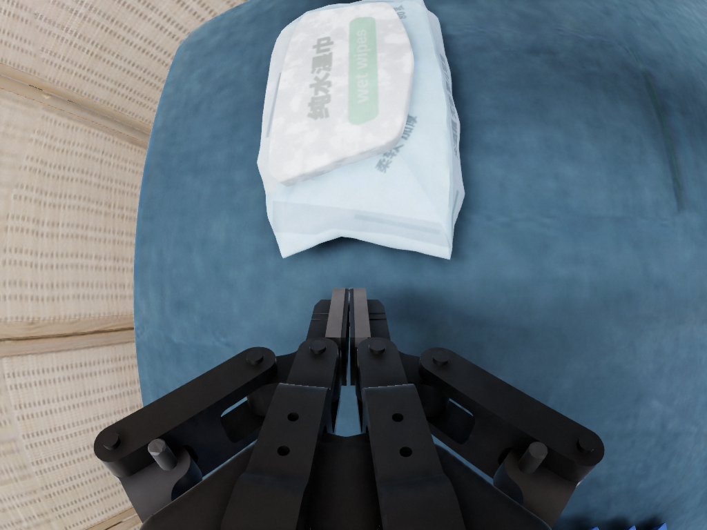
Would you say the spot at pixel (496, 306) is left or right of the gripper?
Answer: right
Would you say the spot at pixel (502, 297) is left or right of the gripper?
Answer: right
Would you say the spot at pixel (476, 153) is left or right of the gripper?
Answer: right
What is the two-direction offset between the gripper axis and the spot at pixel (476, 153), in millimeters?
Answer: 75mm right / 65mm up
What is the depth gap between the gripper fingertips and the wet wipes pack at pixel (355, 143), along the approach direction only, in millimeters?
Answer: 42mm
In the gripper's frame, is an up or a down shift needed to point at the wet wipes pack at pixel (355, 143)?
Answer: up
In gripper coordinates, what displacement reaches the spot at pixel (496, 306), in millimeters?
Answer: 81mm right / 14mm down / 27mm forward
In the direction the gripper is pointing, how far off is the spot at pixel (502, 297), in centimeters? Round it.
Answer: 3cm
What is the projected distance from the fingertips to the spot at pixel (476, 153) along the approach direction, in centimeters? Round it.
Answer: 7cm
